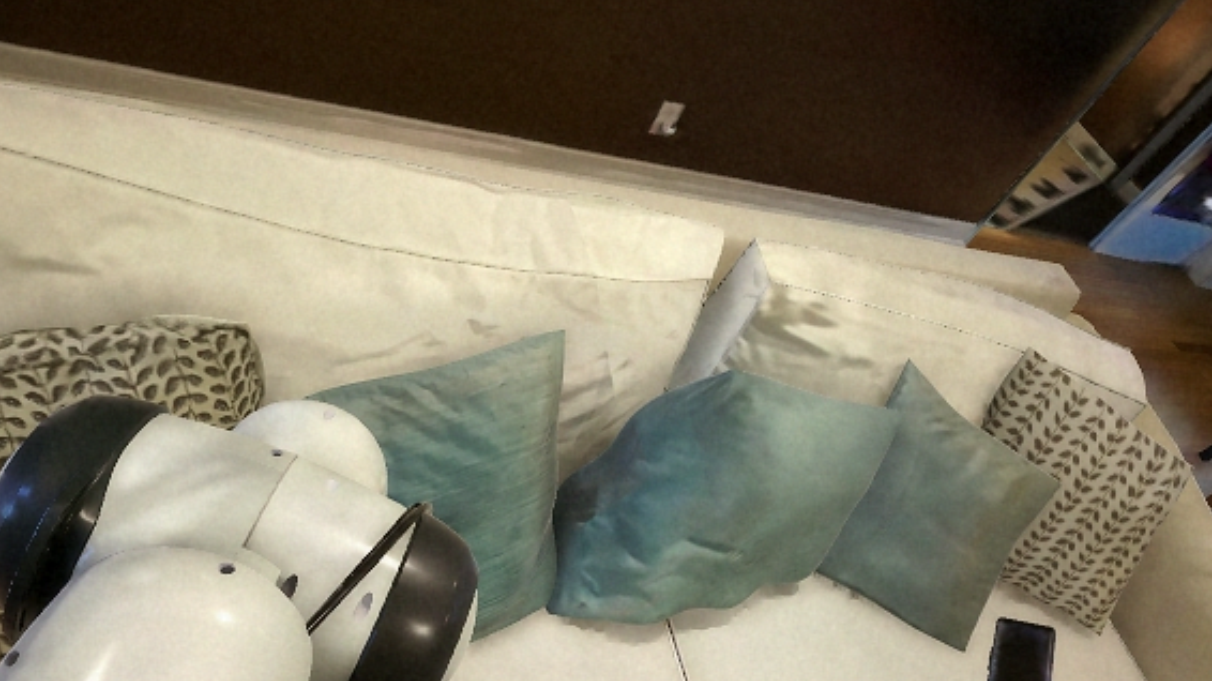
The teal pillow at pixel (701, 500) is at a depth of 124 cm.
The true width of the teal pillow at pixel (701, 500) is 43 cm.
